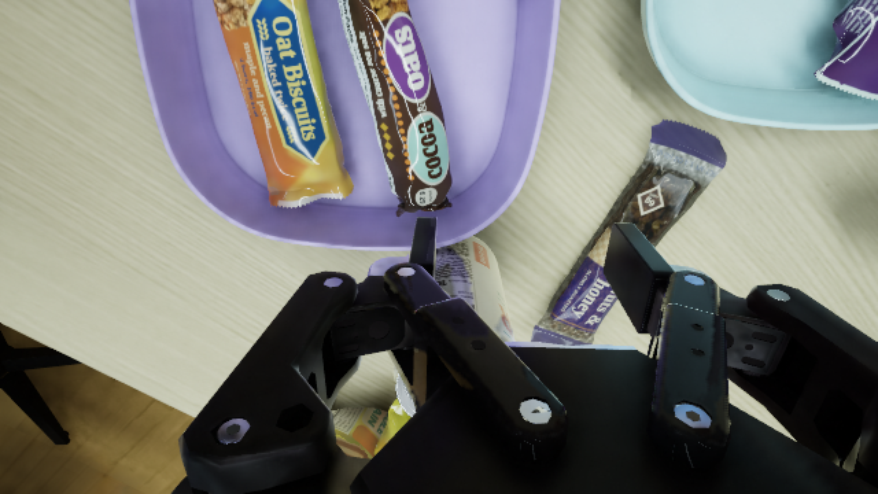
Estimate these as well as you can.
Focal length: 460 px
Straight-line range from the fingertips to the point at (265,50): 140 millimeters.
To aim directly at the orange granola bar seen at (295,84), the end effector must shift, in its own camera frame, up.
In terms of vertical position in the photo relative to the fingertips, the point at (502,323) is further down.
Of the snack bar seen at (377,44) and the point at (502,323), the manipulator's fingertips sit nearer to the point at (502,323).
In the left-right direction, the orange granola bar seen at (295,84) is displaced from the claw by 97 millimeters left.
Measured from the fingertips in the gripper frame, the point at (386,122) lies 57 millimeters left, 29 millimeters up and 66 millimeters forward.
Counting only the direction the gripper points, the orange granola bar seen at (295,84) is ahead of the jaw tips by 64 millimeters.
